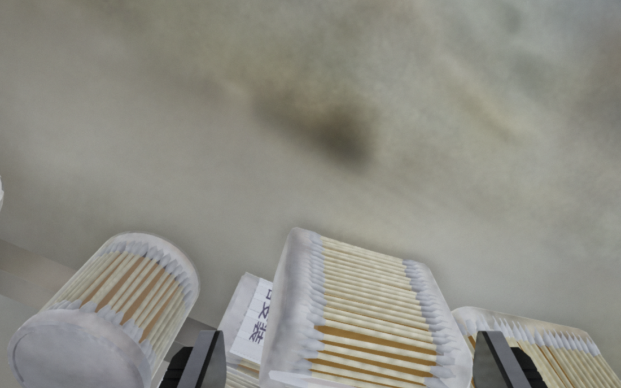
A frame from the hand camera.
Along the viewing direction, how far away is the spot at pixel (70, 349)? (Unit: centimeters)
20.0 centimeters or so.
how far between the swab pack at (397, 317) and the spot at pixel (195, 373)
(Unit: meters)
Looks like 0.091 meters.
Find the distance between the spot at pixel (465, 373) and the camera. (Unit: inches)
About 7.1 inches.
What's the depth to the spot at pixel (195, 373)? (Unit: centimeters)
Somewhere near 14.0 centimeters.
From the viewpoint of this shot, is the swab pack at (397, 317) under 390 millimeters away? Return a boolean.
true
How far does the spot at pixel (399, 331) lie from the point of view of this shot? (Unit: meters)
The camera is 0.186 meters from the spot at pixel (399, 331).
